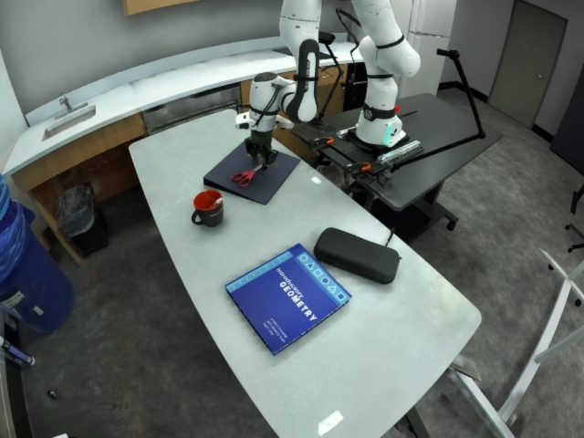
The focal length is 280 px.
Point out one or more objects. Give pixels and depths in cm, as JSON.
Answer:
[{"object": "dark blue binder", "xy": [267, 187], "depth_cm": 96.8}, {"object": "black zippered case", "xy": [352, 249], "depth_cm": 72.3}, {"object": "black bin", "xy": [93, 233], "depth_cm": 155.7}]

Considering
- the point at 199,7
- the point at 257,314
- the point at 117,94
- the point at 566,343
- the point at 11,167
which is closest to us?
the point at 257,314

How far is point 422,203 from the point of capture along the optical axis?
191.4 cm

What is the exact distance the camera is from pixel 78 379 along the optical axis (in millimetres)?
1044

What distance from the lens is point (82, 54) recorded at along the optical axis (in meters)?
1.278

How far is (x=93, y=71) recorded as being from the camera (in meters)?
1.409

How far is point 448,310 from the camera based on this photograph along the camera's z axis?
25.43 inches

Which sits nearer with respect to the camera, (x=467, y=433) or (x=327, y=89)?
(x=467, y=433)

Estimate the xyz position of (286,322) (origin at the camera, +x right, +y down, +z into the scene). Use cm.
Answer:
(-1.1, 23.4, 60.1)

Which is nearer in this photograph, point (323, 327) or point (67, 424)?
point (323, 327)

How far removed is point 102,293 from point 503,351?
2491 mm

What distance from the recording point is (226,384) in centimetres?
115.3

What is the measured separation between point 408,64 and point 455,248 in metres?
1.480

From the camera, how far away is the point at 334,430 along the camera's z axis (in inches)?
18.04

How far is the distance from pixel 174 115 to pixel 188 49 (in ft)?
2.564

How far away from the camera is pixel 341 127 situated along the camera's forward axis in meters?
1.182

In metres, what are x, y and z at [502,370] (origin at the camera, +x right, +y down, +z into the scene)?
(1.210, 0.868, 1.114)

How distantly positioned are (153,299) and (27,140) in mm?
1306
